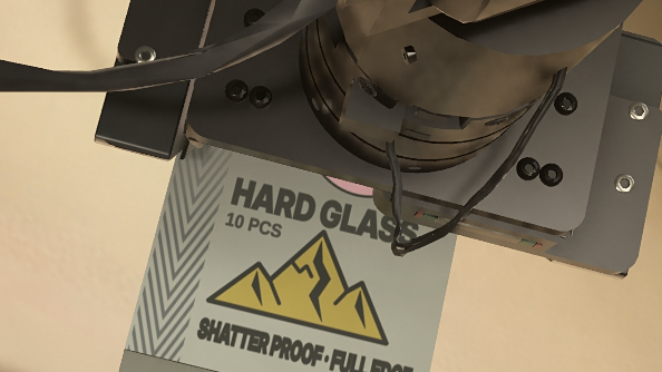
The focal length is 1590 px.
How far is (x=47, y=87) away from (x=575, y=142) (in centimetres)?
19.3

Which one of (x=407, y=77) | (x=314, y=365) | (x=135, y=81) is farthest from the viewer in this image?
(x=314, y=365)

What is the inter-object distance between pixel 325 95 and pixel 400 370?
13.9 centimetres

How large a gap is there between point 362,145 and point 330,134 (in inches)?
0.51

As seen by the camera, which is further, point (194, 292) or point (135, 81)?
point (194, 292)

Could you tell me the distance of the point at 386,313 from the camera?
49.2 cm

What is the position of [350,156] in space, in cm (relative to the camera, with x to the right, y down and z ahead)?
(0.5, -0.7, 39.2)

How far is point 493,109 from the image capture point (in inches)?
13.14

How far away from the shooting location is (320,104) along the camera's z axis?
0.383m

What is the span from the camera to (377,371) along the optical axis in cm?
48.6

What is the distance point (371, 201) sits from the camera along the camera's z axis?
1.650 ft

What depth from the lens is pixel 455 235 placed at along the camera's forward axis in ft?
1.648

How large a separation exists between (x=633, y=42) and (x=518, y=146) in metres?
0.134

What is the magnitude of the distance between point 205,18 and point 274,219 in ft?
0.329

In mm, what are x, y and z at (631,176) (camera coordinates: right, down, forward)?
(79, -3, 423)

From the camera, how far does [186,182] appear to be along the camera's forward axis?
498mm

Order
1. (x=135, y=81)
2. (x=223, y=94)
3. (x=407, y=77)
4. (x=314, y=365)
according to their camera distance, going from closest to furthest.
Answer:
(x=135, y=81), (x=407, y=77), (x=223, y=94), (x=314, y=365)

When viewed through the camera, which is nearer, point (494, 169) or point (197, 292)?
point (494, 169)

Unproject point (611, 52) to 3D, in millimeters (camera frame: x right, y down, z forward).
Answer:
(71, -34, 408)

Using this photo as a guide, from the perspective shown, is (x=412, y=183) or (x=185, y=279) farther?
(x=185, y=279)

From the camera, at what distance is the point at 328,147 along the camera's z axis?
39.1cm

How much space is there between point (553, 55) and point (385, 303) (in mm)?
208

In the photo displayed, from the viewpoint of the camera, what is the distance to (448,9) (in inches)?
9.87
